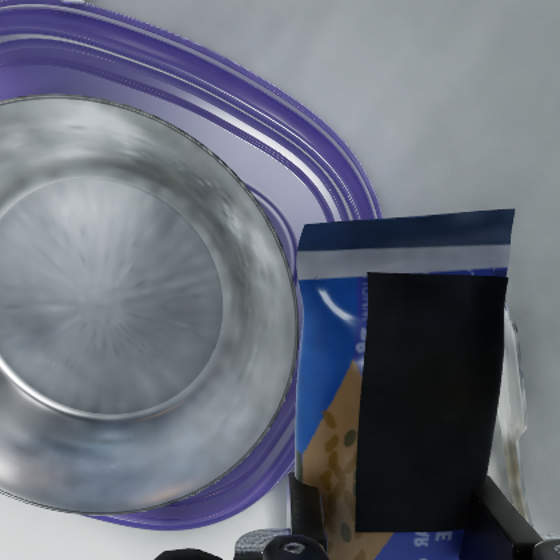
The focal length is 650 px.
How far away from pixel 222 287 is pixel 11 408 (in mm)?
87

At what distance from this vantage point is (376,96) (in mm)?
211

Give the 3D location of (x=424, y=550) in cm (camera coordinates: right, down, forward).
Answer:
(3.6, 6.6, 15.5)

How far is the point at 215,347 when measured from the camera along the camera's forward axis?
22.6 cm

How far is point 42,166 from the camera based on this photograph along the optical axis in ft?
0.679

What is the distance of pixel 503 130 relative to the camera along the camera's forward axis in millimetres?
215

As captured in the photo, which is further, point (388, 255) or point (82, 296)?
point (82, 296)

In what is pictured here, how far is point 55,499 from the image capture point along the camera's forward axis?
0.211 m

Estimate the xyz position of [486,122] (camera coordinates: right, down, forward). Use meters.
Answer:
(0.064, -0.048, 0.214)

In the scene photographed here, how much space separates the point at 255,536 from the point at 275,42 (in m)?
0.146

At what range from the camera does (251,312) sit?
21.7 centimetres

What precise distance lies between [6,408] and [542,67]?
208 millimetres

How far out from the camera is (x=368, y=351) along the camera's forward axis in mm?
140

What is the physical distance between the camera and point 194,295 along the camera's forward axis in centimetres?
22.1

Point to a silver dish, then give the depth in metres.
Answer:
(96, 343), 0.224 metres

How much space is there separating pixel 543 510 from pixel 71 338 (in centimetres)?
19.3

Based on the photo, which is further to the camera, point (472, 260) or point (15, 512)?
point (15, 512)

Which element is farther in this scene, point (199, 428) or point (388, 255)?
point (199, 428)
